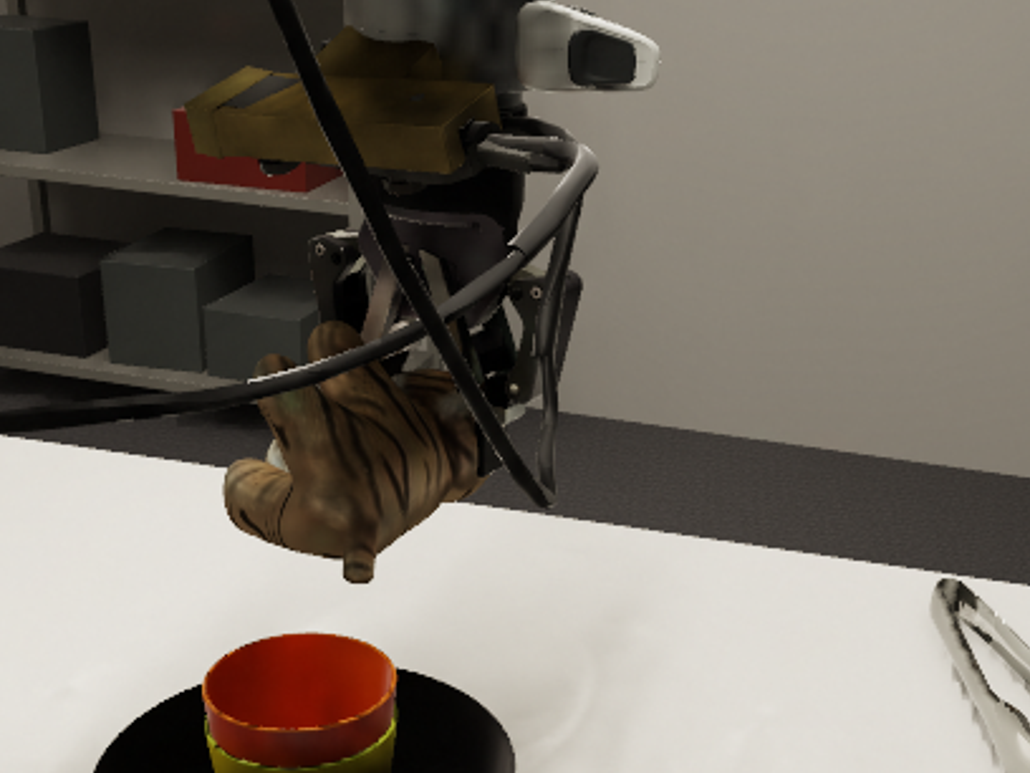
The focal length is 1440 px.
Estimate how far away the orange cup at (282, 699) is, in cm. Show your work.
Real span ≈ 7.8 cm
Opposite edges: (204, 699), (393, 699)
Apparent span = 393 − 204 = 189 px
Depth = focal length × real span / apparent span = 1440 × 7.8 / 189 = 59.4 cm
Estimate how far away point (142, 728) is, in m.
0.623
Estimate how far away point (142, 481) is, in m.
1.016
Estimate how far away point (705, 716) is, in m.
0.776
